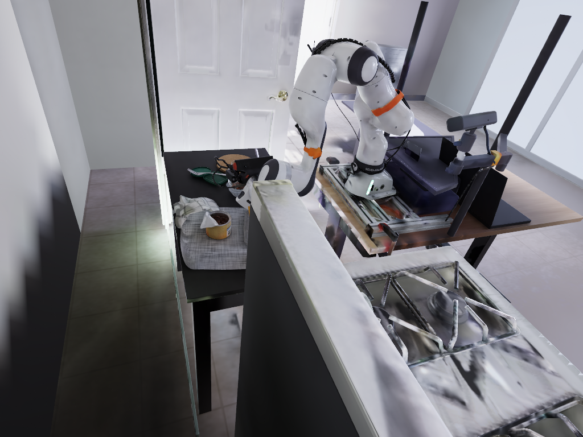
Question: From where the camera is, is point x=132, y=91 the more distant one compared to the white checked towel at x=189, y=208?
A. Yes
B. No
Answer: A

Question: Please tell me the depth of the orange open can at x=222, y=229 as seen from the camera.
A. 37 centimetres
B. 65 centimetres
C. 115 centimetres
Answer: C

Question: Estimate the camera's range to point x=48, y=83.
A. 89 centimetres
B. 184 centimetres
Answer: B

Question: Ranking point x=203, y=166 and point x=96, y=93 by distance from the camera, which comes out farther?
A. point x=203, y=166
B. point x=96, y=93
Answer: B

